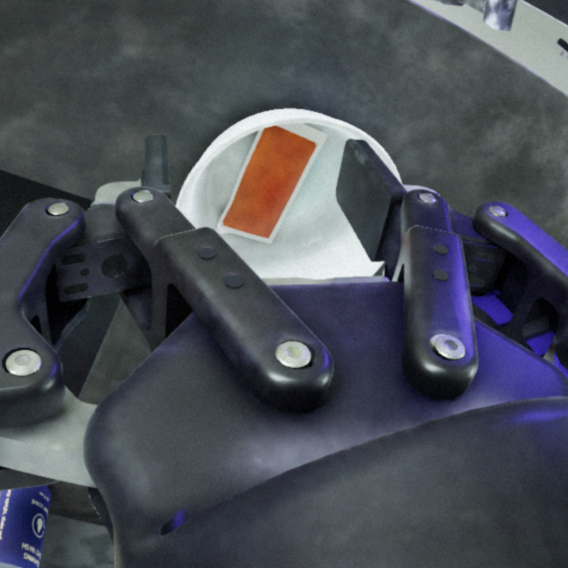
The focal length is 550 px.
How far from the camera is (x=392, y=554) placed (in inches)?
1.54

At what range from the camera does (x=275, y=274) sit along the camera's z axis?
0.326m

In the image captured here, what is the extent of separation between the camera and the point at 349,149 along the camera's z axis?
6.52 inches

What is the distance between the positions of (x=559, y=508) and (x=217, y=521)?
30 mm

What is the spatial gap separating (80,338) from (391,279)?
0.476 m

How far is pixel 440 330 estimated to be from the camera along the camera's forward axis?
3.44 inches

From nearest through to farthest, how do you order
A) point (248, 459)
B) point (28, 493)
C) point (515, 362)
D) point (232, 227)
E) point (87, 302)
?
point (248, 459) → point (515, 362) → point (87, 302) → point (232, 227) → point (28, 493)

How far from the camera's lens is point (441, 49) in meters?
0.280

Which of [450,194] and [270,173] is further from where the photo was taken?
[450,194]

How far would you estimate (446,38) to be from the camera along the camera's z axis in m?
0.276

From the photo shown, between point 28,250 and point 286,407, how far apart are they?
0.184ft

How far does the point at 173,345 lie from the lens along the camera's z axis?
0.086 meters

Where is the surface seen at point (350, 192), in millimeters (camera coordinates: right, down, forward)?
(21, -27, 166)

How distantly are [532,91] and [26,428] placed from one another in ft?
1.089

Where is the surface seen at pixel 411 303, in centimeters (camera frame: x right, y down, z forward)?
(2.2, 0.4, 9.4)

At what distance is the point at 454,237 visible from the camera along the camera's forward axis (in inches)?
4.38

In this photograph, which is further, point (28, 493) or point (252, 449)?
point (28, 493)

